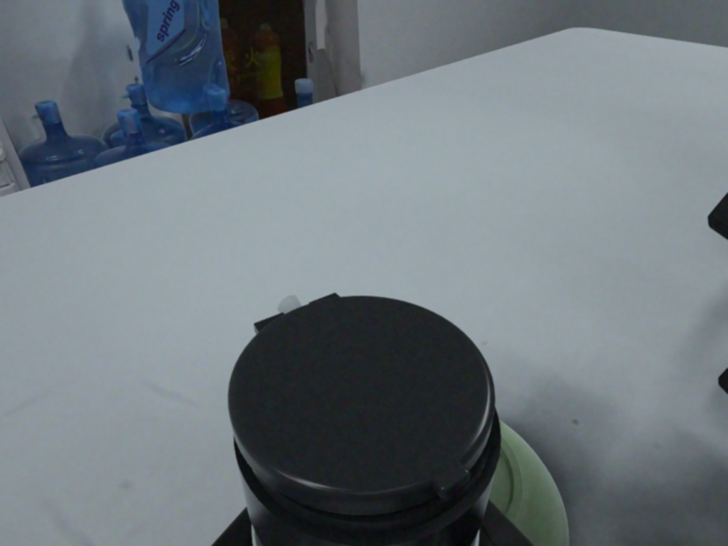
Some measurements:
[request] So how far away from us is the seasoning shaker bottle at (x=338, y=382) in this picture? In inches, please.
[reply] 2.7 in or so.
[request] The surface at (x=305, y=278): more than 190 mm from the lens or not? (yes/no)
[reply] Yes
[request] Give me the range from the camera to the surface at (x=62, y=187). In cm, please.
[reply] It's about 42.2 cm away.
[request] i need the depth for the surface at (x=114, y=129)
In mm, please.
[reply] About 1717 mm from the camera.
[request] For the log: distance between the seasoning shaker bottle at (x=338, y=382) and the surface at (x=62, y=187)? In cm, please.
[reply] approx 44.1 cm
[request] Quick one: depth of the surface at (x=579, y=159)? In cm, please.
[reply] That's 47.0 cm.
